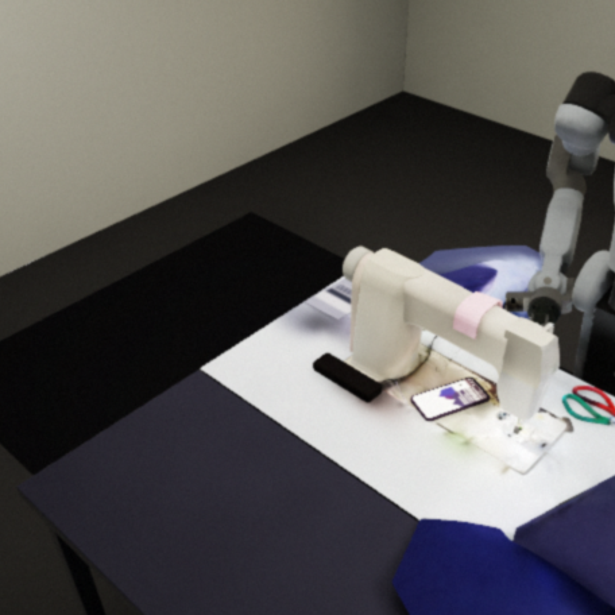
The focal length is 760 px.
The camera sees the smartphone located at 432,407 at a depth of 1.58 meters.
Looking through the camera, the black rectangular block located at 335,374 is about 1.65 meters away.
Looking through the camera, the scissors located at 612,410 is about 1.56 meters away.
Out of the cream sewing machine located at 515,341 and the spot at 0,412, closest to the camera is the cream sewing machine located at 515,341.
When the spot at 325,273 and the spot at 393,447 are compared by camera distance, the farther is the spot at 325,273.
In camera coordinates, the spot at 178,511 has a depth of 1.40 meters.
